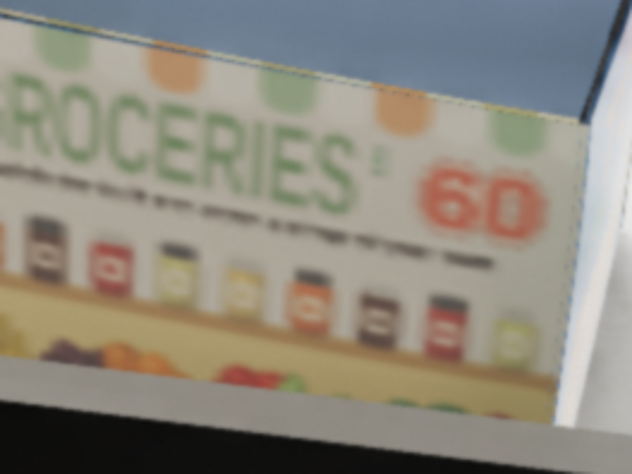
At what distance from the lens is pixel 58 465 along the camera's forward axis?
28.38 inches

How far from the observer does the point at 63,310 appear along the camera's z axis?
0.789 meters

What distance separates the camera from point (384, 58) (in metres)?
0.733

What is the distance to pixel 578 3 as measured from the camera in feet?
2.466

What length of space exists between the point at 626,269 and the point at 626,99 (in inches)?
6.86

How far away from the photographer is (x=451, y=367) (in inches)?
30.34

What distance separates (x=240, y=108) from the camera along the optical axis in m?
0.740

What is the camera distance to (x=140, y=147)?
754mm

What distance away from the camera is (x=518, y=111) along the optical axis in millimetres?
721

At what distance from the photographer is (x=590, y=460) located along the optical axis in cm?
71.1

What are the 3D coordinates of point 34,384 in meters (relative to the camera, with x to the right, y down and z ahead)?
(-0.067, 0.035, 0.718)

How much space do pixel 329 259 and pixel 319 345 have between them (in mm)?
28

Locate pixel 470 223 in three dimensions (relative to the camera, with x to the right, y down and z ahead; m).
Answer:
(0.038, -0.003, 0.744)

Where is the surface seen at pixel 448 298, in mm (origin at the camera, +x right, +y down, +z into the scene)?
(33, 15, 758)
